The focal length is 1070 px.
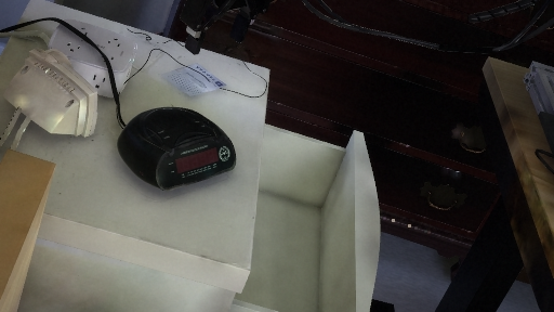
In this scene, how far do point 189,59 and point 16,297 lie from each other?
0.511 meters

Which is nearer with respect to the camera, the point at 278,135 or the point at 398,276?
the point at 278,135

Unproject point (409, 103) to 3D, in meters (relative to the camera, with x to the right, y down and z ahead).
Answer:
(0.278, -0.110, 2.231)

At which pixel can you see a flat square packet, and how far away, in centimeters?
(185, 82), 145.2 centimeters

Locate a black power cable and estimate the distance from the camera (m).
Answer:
(115, 96), 1.320 m

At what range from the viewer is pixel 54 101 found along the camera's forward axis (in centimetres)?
124.3

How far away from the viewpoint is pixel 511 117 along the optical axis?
1.644 metres

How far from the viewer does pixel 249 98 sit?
1.484 m

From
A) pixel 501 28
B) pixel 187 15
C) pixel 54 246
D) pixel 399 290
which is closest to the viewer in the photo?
pixel 54 246

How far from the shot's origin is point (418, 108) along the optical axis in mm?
2237

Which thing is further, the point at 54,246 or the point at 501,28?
the point at 501,28

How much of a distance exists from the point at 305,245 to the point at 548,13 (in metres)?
0.839

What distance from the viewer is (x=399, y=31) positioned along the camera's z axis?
2.143m

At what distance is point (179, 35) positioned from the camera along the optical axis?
7.133ft

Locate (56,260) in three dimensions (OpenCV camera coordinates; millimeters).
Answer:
(-247, 117, 1197)

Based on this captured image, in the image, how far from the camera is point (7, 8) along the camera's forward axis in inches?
96.49

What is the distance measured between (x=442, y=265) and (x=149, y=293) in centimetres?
142.1

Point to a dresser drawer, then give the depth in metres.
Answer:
(473, 197), 2.353 metres

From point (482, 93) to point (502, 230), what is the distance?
11.29 inches

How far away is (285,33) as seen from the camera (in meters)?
2.158
